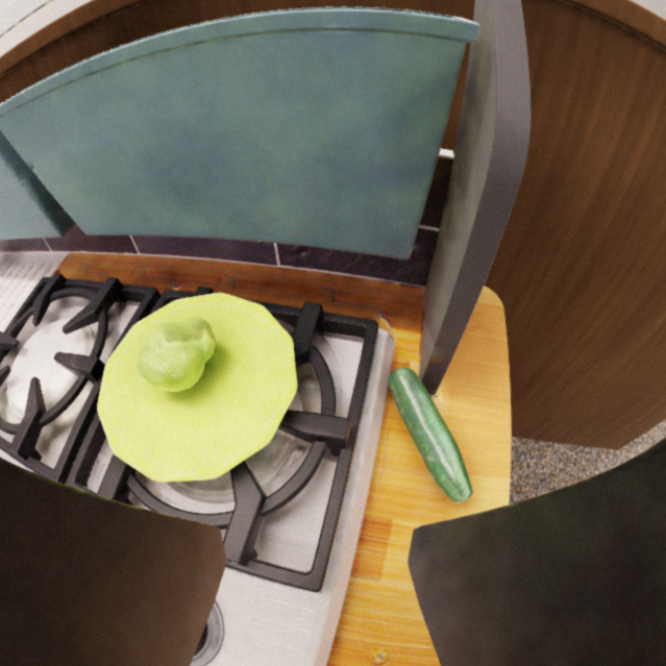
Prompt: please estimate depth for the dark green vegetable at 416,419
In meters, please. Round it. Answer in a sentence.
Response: The dark green vegetable at 416,419 appears at a camera distance of 0.16 meters.

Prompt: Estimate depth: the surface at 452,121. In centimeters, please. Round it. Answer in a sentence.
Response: The surface at 452,121 lies at roughly 26 centimeters from the camera.

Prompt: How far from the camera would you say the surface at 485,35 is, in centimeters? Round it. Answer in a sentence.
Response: The surface at 485,35 is at a depth of 8 centimeters.

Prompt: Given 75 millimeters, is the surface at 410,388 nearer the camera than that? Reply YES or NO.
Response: NO.

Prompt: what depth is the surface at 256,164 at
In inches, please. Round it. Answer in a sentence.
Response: The surface at 256,164 has a depth from the camera of 6 inches.

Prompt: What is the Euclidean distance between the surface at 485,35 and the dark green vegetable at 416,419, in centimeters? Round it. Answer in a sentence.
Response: A straight line from the surface at 485,35 to the dark green vegetable at 416,419 would be 16 centimeters long.

